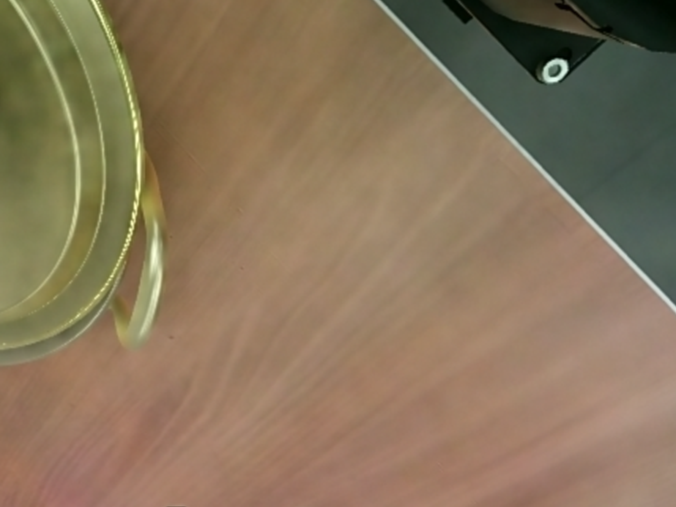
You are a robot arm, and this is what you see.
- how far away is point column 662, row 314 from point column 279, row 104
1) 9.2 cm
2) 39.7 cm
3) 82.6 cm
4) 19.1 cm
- 4) 19.1 cm
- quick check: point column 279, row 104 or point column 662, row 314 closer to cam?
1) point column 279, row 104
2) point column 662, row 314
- 1) point column 279, row 104
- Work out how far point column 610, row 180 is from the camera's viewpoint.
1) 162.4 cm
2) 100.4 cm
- 2) 100.4 cm
